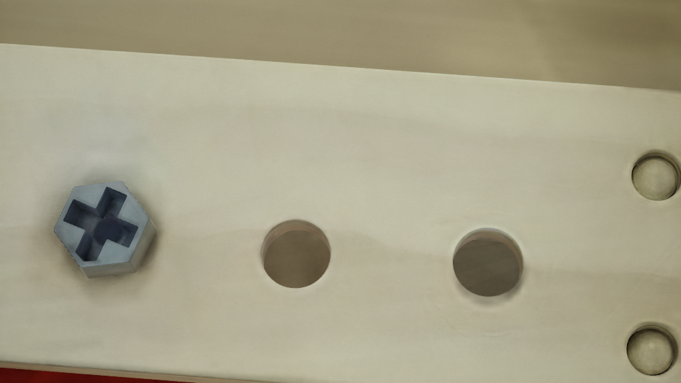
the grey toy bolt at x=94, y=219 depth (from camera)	34 centimetres
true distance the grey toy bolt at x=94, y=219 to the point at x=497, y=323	9 centimetres
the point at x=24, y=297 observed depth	34 centimetres
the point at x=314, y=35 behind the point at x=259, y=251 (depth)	14 centimetres
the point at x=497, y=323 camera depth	34 centimetres
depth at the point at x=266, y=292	34 centimetres
